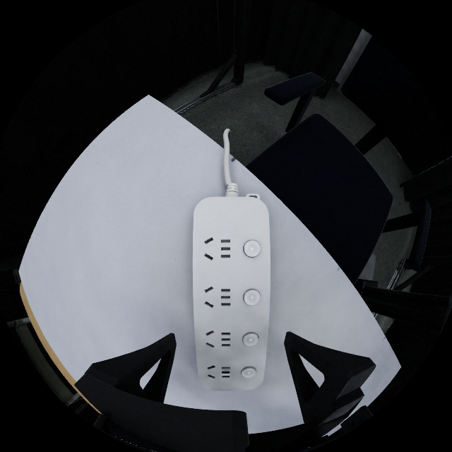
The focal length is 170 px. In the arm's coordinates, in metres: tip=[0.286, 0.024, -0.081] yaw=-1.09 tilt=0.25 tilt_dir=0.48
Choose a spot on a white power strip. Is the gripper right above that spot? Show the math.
White power strip: at (227, 312)
Going straight down, the gripper lands at: (230, 332)
Error right in the image ≈ -0.002 m
Error up in the image ≈ 0.020 m
Image right, in the arm's axes = (cos(yaw), sin(yaw)) = (cos(-1.09), sin(-1.09)) = (0.462, -0.887)
Image up, in the arm's axes = (-sin(yaw), cos(yaw)) = (0.887, 0.462)
Move = error right * image right + error up * image up = -0.002 * (0.462, -0.887) + 0.020 * (0.887, 0.462) = (0.017, 0.011) m
Goal = tip + move = (0.286, 0.024) + (0.017, 0.011) = (0.303, 0.035) m
Distance to move = sqrt(0.017^2 + 0.011^2) = 0.02025 m
Lined up (within 0.02 m)? 0.02025 >= 0.02, so no
